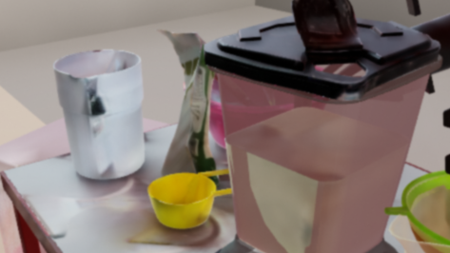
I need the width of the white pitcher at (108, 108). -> about 111 mm
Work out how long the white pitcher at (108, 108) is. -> about 196 mm
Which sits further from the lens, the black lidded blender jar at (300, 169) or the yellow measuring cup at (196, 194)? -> the yellow measuring cup
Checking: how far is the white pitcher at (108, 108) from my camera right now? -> about 744 mm
